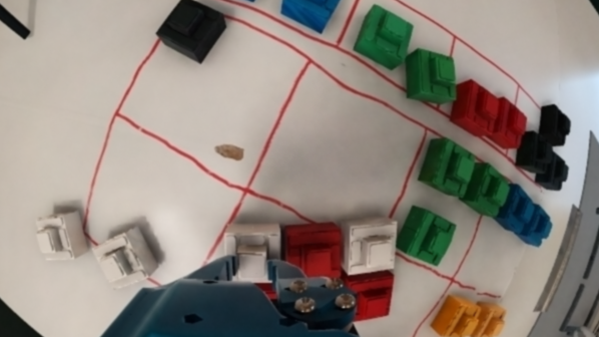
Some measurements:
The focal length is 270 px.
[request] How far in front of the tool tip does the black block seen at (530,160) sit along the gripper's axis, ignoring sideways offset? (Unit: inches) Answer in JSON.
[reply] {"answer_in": 0.5}
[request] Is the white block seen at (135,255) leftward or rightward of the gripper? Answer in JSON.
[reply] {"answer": "left"}
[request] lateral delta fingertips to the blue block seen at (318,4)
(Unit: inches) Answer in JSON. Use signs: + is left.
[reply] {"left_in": -1.4}
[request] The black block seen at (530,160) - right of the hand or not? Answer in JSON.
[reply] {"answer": true}
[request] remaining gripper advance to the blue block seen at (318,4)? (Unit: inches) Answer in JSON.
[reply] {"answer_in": 0.6}
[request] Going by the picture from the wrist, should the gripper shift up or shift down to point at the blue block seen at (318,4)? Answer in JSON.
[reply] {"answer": "up"}
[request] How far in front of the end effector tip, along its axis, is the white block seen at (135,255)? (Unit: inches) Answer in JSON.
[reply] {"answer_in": 0.2}
